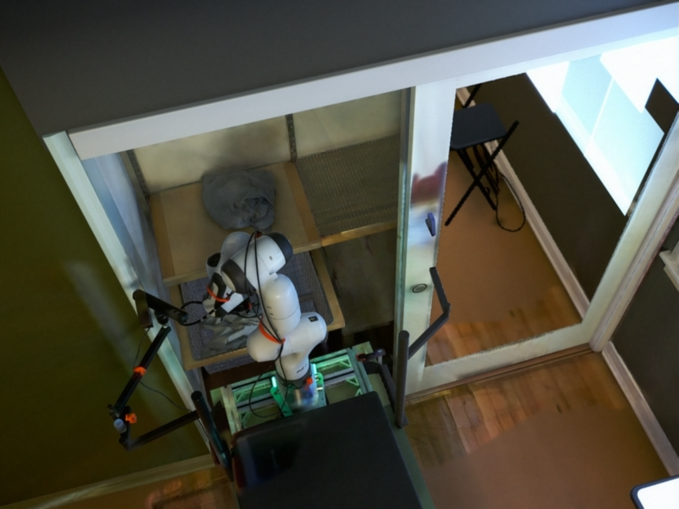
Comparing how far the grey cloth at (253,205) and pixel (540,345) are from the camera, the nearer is the grey cloth at (253,205).
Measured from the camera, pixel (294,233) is 277 cm away.
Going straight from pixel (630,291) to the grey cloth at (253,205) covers 166 cm.
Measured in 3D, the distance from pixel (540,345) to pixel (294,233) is 140 cm.
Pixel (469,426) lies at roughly 337 cm from the camera.
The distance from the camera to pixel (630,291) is 313 cm.
